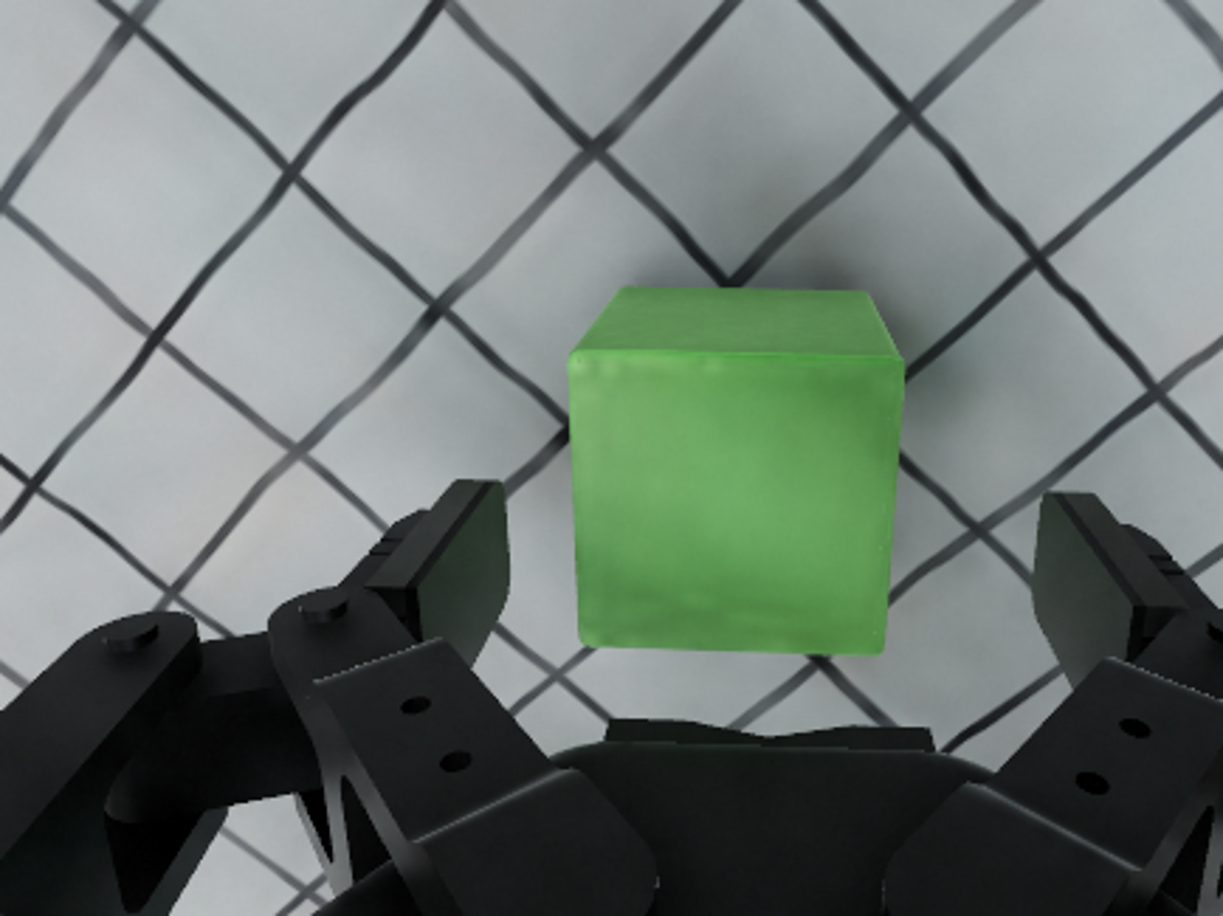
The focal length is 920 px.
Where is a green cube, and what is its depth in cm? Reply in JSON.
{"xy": [739, 472], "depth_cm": 14.0}
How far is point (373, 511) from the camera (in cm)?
20.2
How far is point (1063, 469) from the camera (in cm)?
19.3
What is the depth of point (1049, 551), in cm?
13.9
